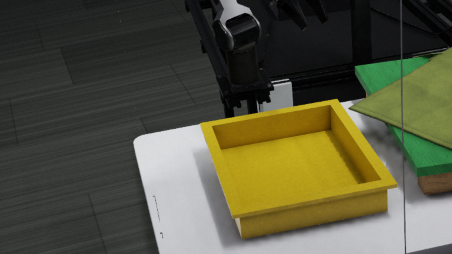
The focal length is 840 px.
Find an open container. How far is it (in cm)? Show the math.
Pixel: (282, 179)
Opposite edges: (219, 181), (374, 151)
Span in the image = √((374 - 219)² + (181 - 151)²) = 158 px
Actual span ≈ 30.3 cm
Distance from the camera = focal length × actual span / span in the image = 840 × 30.3 / 158 = 161.1 cm
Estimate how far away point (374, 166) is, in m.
1.564
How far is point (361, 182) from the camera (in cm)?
163.3
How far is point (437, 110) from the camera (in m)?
1.700
